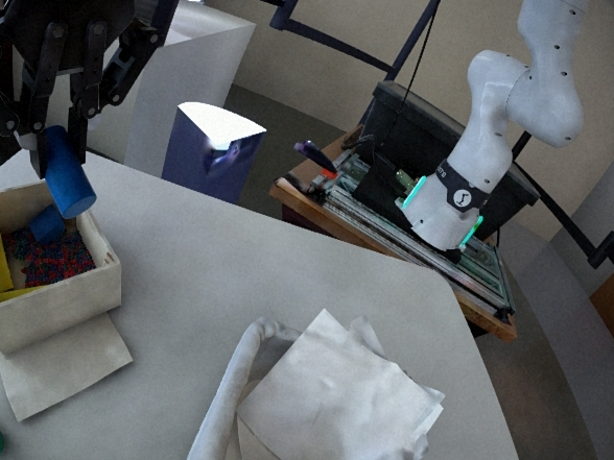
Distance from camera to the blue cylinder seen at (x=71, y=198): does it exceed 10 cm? Yep
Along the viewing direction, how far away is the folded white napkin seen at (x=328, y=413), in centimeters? 22
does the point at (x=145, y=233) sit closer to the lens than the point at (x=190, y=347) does Nope
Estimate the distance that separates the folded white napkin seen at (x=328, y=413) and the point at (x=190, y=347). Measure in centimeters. 14
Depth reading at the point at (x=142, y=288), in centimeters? 29
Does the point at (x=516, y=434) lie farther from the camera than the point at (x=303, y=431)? Yep
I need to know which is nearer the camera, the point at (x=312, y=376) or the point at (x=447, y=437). point at (x=312, y=376)
